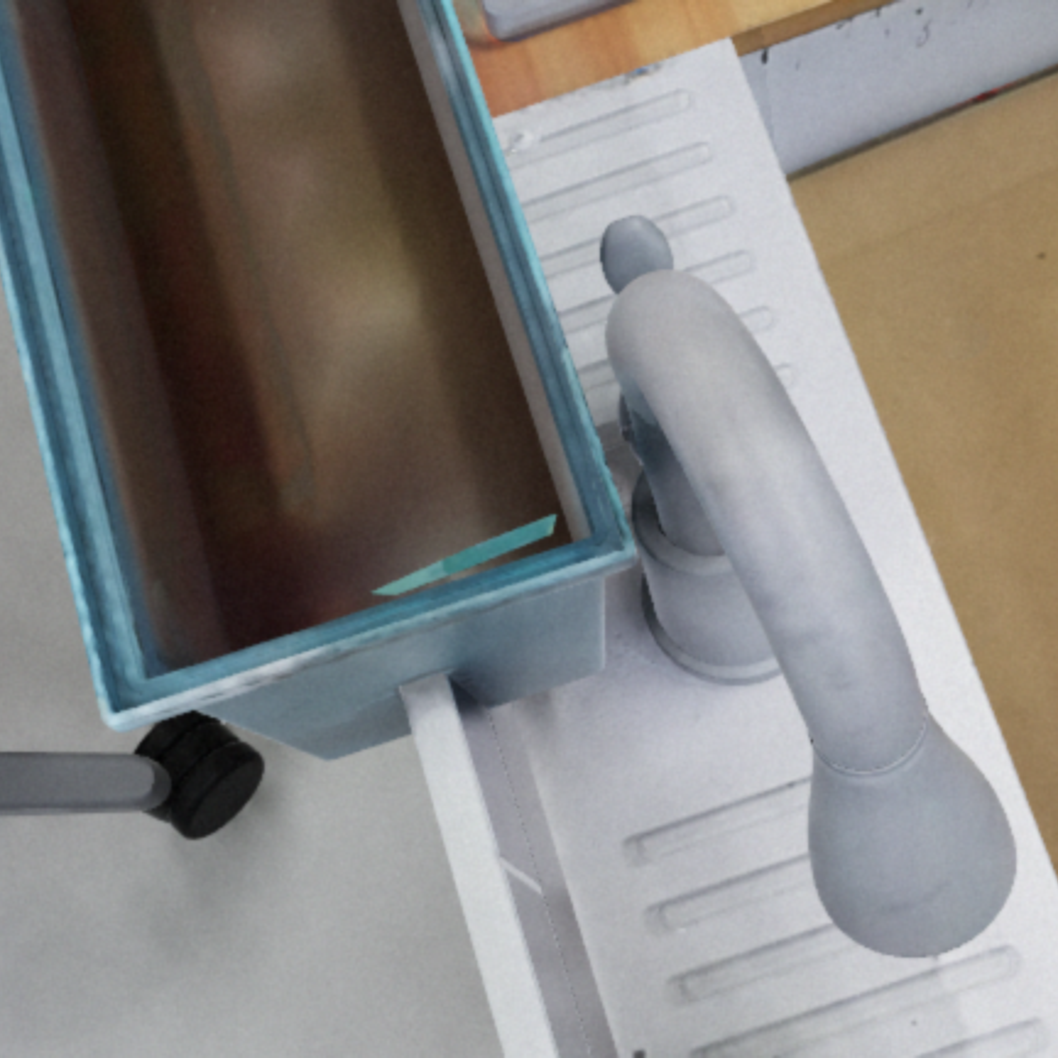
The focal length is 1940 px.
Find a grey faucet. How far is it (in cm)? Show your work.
Pixel: (914, 833)
Edges: (664, 269), (952, 950)
Size in pixels = √((952 − 664)² + (950 − 269)²) = 739 px
Actual size ≈ 13.0 cm
Distance from the camera = focal length × actual size ÷ size in pixels = 1940 × 13.0 ÷ 739 = 34.1 cm
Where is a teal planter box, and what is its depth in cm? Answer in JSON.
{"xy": [361, 400], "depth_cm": 42.9}
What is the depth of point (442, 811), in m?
0.40
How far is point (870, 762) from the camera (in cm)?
30.8
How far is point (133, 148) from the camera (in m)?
0.46
